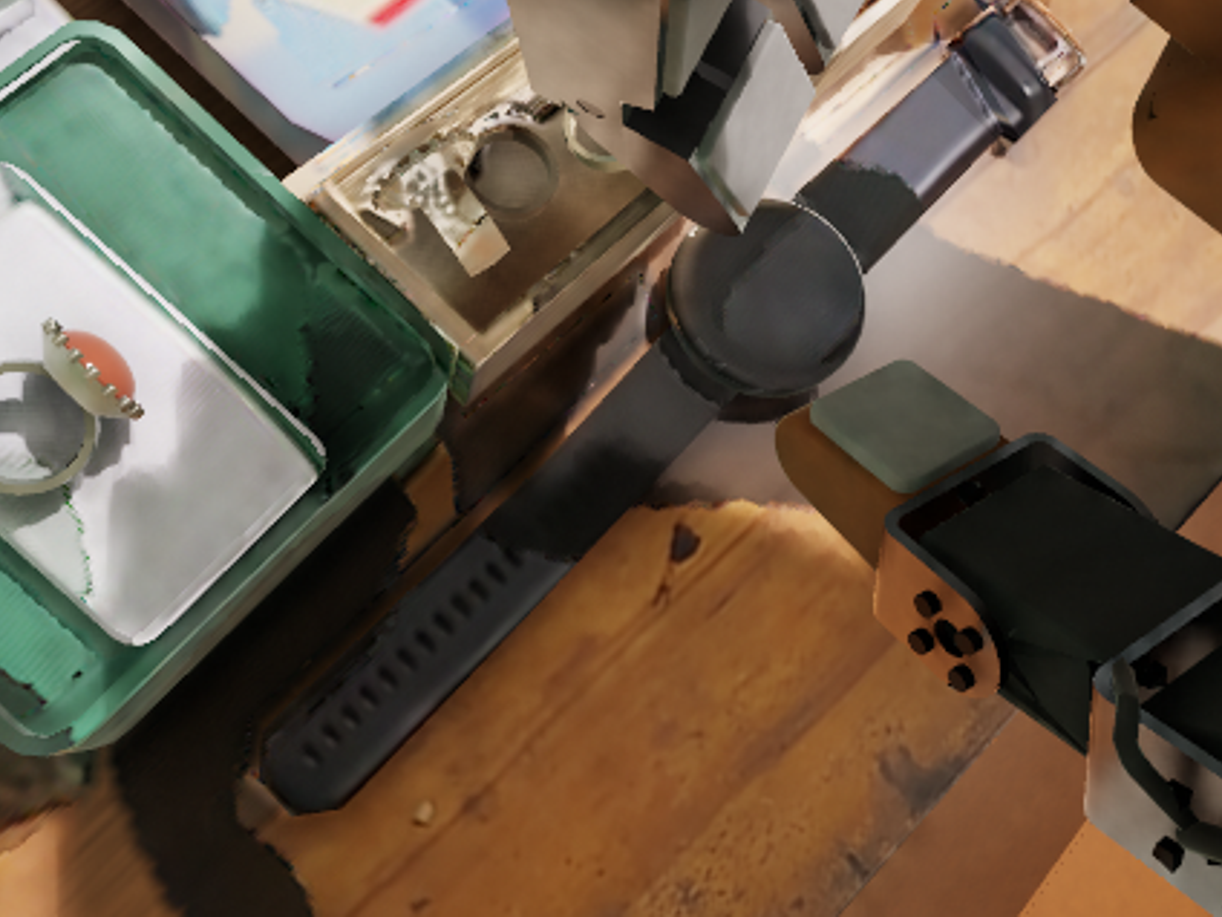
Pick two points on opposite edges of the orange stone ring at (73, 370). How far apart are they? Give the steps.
Real size ~ 2.0 cm
Edge pixels: (4, 360), (83, 469)
Size in the image = sqrt((83 - 4)**2 + (469 - 360)**2) = 135 px
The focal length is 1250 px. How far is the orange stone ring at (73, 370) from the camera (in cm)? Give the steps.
Depth = focal length * real size / size in the image = 1250 * 2.0 / 135 = 18.5 cm
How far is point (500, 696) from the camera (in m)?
0.257
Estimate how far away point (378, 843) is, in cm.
24.5
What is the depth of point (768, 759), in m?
0.266
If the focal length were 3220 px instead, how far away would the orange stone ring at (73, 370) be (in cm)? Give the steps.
Depth = focal length * real size / size in the image = 3220 * 2.0 / 135 = 47.7 cm
